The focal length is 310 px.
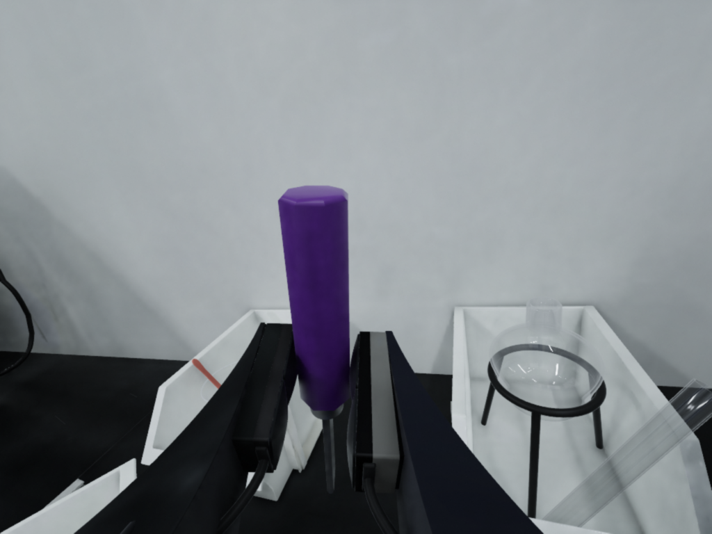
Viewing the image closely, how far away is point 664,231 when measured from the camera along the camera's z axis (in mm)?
307

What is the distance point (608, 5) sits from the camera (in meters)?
0.26

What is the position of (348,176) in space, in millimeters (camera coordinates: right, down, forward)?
(-9, -110, 373)

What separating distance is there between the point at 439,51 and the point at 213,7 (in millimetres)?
256

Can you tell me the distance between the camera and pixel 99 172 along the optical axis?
0.48 meters

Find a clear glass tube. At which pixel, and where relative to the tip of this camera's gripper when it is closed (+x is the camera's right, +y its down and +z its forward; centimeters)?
(578,503), offset (17.2, 14.2, 10.6)

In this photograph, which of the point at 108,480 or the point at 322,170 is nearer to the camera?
the point at 108,480

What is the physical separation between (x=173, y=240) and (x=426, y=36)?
0.44 metres

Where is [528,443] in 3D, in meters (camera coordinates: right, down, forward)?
(0.179, 0.184, 0.322)

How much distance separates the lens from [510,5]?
0.28m

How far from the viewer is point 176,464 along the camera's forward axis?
2.59 inches

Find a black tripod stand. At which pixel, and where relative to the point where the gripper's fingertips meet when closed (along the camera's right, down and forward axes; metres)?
[532, 484], offset (0.146, 0.136, 0.117)

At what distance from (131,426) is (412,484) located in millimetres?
550

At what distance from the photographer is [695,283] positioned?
1.036 feet

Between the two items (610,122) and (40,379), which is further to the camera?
(40,379)

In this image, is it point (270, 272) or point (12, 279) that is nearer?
point (270, 272)

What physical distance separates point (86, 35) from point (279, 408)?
1.856ft

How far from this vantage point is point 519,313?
372 mm

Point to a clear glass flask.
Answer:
[570, 376]

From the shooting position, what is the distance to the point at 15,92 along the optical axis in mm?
466
